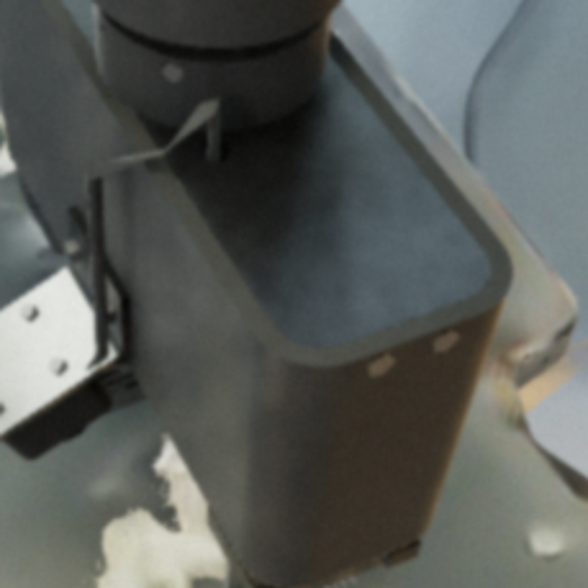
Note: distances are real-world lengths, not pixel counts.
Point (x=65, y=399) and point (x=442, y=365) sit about 3.8 in from each other.
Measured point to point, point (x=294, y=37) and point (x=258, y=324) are 2.1 in apart.
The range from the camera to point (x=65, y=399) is 12.1 in.
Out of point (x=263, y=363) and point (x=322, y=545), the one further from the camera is point (x=322, y=545).
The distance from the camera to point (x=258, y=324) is 9.2 in.
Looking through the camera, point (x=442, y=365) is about 9.7 in away.
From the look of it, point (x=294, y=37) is 10.1 in from the camera.
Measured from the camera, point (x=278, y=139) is 10.3 in away.
